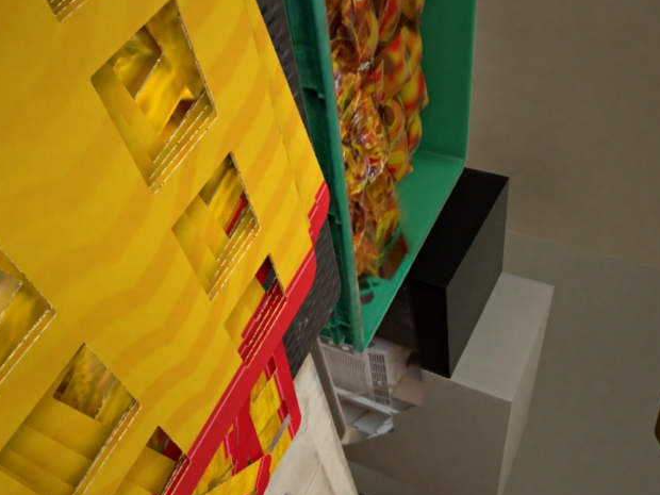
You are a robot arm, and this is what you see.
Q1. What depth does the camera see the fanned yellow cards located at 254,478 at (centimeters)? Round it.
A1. It's 49 cm away.

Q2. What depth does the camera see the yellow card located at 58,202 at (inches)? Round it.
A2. I'd say 6 in.

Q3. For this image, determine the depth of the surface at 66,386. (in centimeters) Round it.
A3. Estimated at 21 cm.

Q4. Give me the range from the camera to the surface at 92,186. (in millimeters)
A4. The camera is 158 mm from the surface at 92,186.

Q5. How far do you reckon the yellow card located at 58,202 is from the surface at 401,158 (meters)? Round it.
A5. Around 0.75 m, point to point.

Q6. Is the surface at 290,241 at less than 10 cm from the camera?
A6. nope

